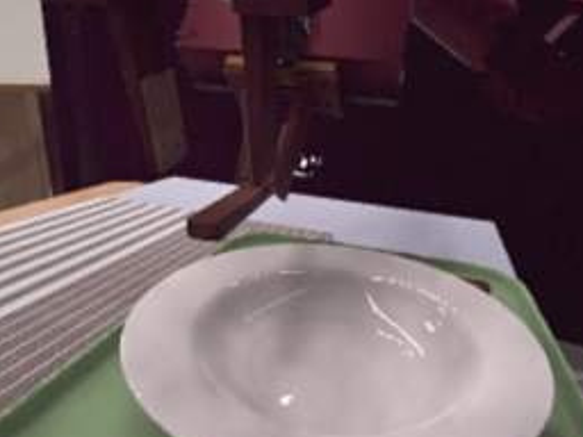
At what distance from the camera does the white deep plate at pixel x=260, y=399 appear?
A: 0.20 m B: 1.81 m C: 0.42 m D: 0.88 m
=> A
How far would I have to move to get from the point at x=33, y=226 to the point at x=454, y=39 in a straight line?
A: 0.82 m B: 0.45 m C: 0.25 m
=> B
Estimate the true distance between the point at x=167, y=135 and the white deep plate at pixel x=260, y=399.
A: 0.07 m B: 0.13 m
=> B
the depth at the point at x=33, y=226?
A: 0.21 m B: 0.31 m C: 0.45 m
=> C
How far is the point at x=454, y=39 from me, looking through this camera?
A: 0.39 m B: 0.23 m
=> A
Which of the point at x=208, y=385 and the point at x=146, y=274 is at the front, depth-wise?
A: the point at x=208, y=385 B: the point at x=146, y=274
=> A
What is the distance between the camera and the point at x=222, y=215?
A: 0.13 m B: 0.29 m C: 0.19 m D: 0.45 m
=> C
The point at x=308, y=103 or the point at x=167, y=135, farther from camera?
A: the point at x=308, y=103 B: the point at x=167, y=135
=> A
